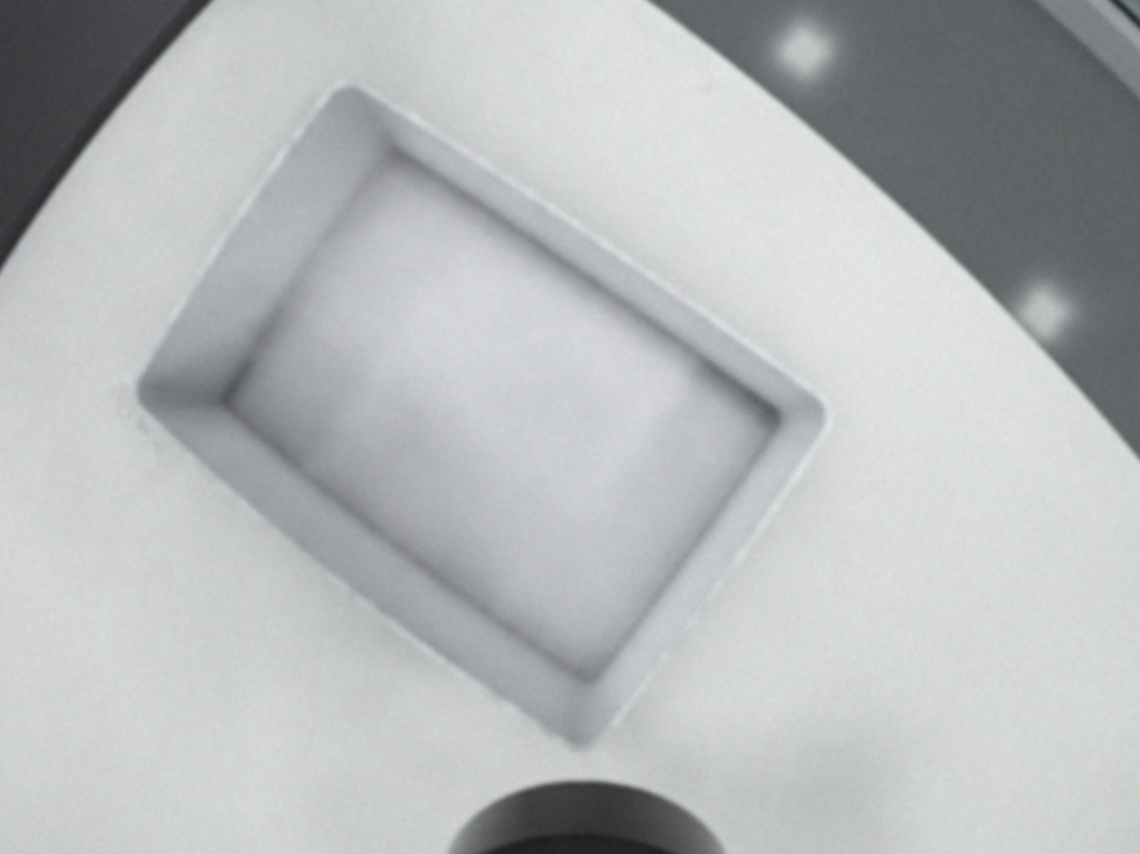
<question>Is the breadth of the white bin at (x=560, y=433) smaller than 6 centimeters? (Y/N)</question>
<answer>N</answer>
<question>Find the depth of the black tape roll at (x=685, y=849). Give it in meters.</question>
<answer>approx. 0.100 meters</answer>
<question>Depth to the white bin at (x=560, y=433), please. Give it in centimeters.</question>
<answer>approx. 22.5 centimeters</answer>
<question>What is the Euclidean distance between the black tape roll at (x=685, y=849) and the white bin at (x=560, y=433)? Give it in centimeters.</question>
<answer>approx. 13.9 centimeters</answer>
